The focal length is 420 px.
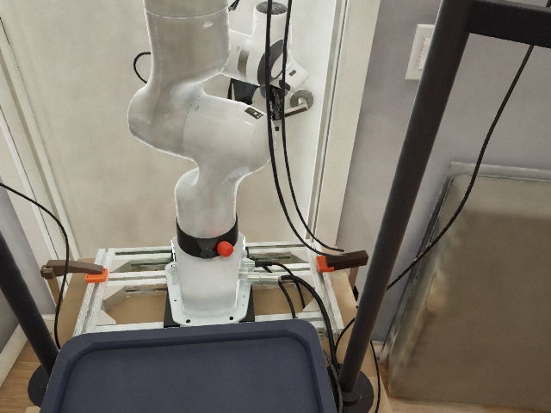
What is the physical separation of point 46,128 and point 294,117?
2.338ft

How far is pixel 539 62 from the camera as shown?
0.940m

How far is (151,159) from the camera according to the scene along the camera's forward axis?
1.285 meters

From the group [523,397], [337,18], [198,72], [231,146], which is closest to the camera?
[198,72]

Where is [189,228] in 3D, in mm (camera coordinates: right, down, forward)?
(-155, 40, 760)

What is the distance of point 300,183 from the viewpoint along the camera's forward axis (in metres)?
1.375

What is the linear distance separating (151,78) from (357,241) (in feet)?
2.796

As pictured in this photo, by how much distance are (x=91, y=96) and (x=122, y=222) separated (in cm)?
45.3

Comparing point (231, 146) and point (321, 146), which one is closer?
point (231, 146)

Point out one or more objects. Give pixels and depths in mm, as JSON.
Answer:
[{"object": "grey board", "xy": [459, 168], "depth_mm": 1068}]

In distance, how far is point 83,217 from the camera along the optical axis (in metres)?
1.409

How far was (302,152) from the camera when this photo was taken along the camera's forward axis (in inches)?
51.24

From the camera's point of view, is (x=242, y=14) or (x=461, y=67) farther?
(x=242, y=14)

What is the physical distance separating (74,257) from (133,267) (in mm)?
672

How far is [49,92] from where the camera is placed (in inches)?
44.71

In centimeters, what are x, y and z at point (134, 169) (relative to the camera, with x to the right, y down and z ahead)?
(-43.7, -11.3, 130.5)

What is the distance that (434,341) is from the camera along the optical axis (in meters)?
1.284

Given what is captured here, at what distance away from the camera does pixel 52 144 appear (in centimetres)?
123.3
